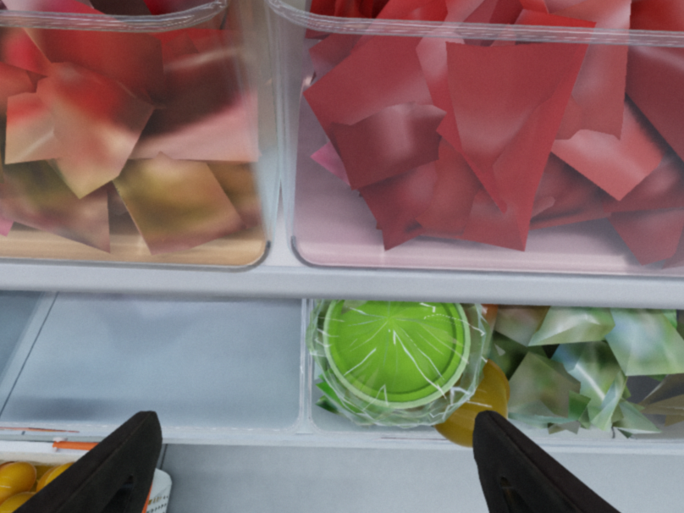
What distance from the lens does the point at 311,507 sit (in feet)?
2.071

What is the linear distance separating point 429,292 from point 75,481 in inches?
5.33

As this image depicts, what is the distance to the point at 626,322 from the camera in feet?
0.852

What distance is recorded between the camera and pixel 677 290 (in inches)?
6.31

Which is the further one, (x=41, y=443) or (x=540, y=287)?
(x=41, y=443)

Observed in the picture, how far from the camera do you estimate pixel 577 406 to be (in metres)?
0.288

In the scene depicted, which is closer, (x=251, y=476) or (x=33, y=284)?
(x=33, y=284)

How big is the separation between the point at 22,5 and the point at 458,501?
2.863ft

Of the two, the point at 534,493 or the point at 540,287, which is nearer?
the point at 534,493

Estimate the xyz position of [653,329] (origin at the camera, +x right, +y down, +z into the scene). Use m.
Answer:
(0.226, 0.053, 0.257)

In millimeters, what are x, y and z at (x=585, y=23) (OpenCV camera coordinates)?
(68, -67, 96)

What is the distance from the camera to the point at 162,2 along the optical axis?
8.8 centimetres

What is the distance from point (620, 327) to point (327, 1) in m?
0.297

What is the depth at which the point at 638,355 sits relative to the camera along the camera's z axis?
250mm

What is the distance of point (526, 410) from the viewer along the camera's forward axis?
0.296 meters

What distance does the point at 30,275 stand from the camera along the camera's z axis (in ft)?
0.429

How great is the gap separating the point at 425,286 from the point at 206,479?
726 millimetres
